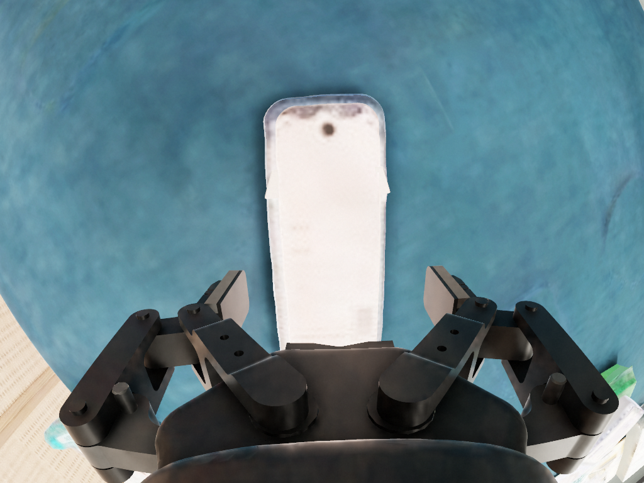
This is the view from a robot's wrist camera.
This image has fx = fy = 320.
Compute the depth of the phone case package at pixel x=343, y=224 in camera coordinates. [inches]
7.0 in.

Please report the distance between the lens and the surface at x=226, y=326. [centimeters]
The surface at x=226, y=326 sits about 8.6 cm away.

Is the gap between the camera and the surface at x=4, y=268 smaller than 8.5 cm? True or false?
False

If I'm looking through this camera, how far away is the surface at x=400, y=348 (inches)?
It's 3.3 in away.

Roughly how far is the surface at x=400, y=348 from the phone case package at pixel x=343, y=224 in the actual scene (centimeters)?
Estimated: 10.2 cm.

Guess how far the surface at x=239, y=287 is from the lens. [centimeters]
Depth: 13.8 cm.

